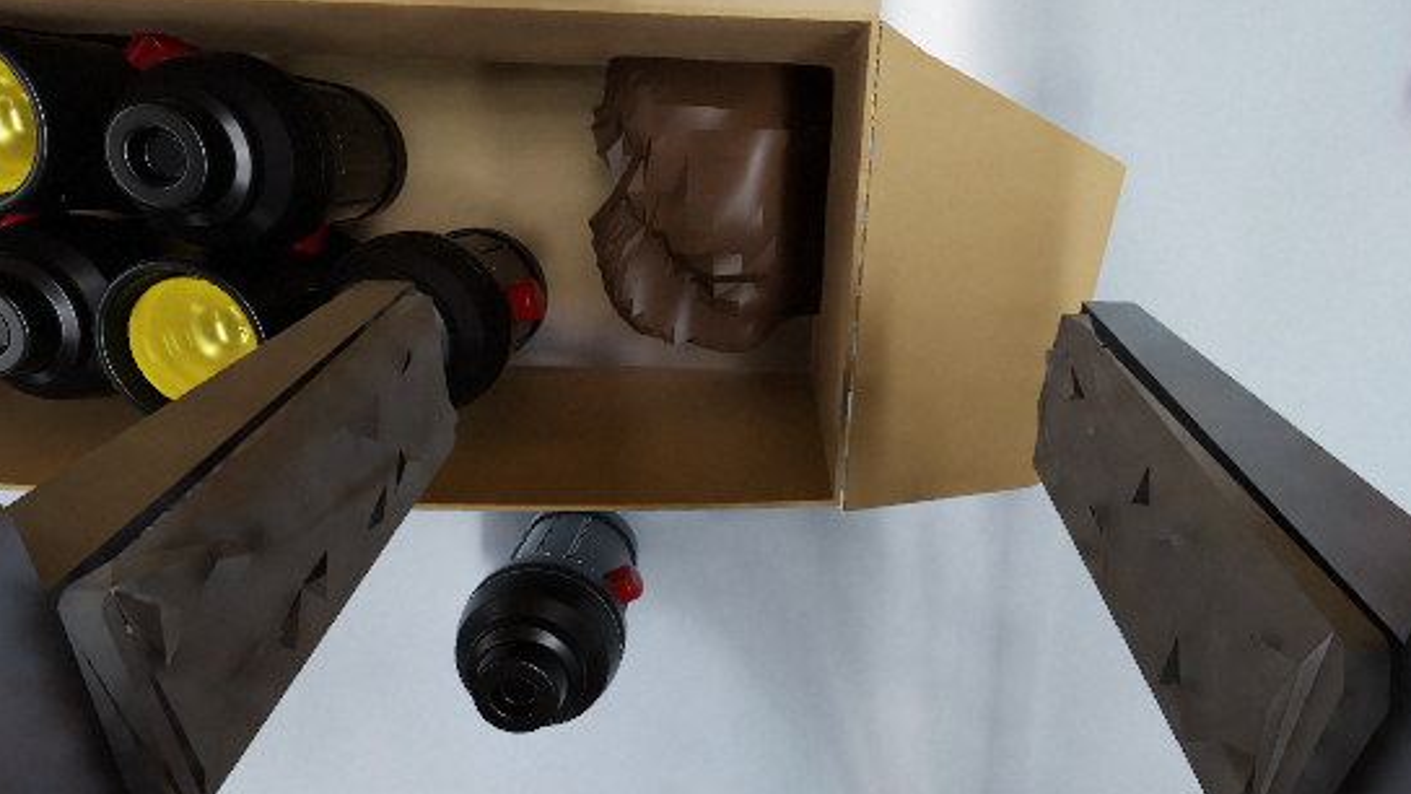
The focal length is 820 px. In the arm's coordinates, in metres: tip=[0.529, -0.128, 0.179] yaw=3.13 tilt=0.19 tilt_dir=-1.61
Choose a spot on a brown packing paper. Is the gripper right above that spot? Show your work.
Brown packing paper: at (732, 203)
Going straight down, the gripper lands at: (756, 241)
Offset right in the picture ~ -0.005 m
Offset up in the picture ~ 0.008 m
Picture right, in the arm's axes = (cos(yaw), sin(yaw)) = (cos(3.13), sin(3.13)) = (-1.000, 0.012)
Picture up, in the arm's axes = (-sin(yaw), cos(yaw)) = (-0.012, -1.000)
Move = offset right * picture right + offset up * picture up = -0.005 * (-1.000, 0.012) + 0.008 * (-0.012, -1.000) = (0.005, -0.008) m
New position = tip + move = (0.529, -0.128) + (0.005, -0.008) = (0.534, -0.136) m
Distance to move = sqrt(0.005**2 + (-0.008)**2) = 0.009 m
Lined up (within 0.02 m)? 0.009 < 0.02, so yes
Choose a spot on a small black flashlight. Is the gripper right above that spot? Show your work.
Small black flashlight: at (533, 657)
Going straight down, the gripper lands at: (756, 241)
Offset right in the picture ~ -0.045 m
Offset up in the picture ~ -0.087 m
Picture right, in the arm's axes = (cos(yaw), sin(yaw)) = (cos(3.13), sin(3.13)) = (-1.000, 0.012)
Picture up, in the arm's axes = (-sin(yaw), cos(yaw)) = (-0.012, -1.000)
Move = offset right * picture right + offset up * picture up = -0.045 * (-1.000, 0.012) + (-0.087) * (-0.012, -1.000) = (0.046, 0.086) m
New position = tip + move = (0.529, -0.128) + (0.046, 0.086) = (0.575, -0.042) m
Distance to move = sqrt(0.046**2 + 0.086**2) = 0.098 m
Lined up (within 0.02 m)? 0.098 >= 0.02, so no
